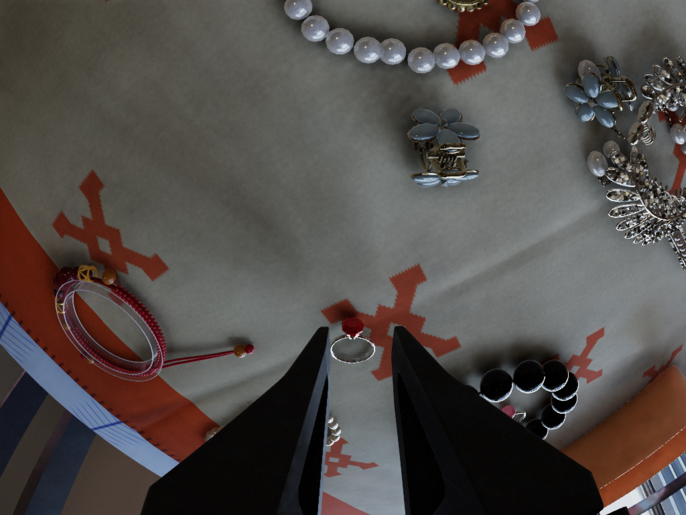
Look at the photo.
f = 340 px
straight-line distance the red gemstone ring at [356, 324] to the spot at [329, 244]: 0.03 metres
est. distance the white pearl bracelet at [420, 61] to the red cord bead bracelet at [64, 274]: 0.15 metres
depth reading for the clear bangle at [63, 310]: 0.12 metres
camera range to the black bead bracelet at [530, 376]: 0.13 metres
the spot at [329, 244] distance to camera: 0.11 metres
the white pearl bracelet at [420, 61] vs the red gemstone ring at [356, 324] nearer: the white pearl bracelet
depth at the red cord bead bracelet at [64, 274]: 0.11 metres
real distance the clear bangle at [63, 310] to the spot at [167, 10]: 0.13 metres
